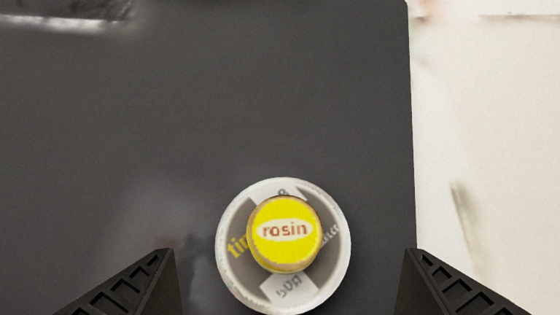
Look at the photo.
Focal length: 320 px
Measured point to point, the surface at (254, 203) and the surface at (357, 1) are 19.0 cm apart.
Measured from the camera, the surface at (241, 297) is 12.2 cm away.
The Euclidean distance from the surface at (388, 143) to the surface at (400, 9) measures 11.9 cm.
